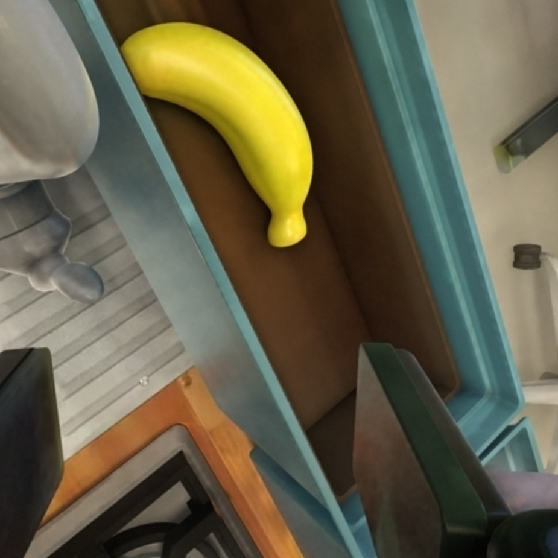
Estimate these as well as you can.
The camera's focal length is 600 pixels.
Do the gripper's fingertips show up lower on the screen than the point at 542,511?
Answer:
no
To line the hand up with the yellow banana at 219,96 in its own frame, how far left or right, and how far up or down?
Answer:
0.004 meters to the left, 0.046 meters up
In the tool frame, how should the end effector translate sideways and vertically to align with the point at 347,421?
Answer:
0.050 meters to the right, 0.093 meters down
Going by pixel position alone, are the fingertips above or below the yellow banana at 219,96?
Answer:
below
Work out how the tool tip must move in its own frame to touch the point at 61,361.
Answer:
0.093 meters to the left, 0.088 meters down, 0.210 meters forward
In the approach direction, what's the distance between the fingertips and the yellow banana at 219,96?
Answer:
0.123 meters
